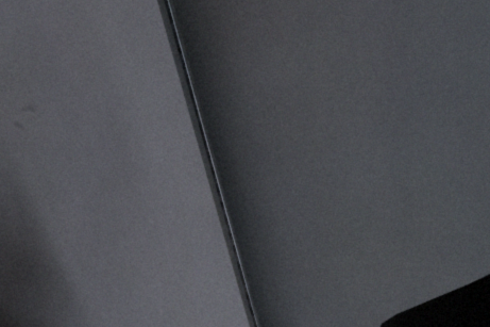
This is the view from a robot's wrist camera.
Do you need to move left to be aligned with the spot at pixel (104, 196)?
yes
How far is the spot at pixel (70, 289) displaced sideways from the gripper fingers? (Unit: mm) Count right as positive.
-122
Do you need to move left to be aligned with the spot at pixel (63, 137)?
yes
Looking at this photo, what's the depth of the spot at pixel (70, 289)? (Unit: mm)
397
Does the TCP fall short of the spot at pixel (104, 196) after 200 millimetres along its heading?
yes
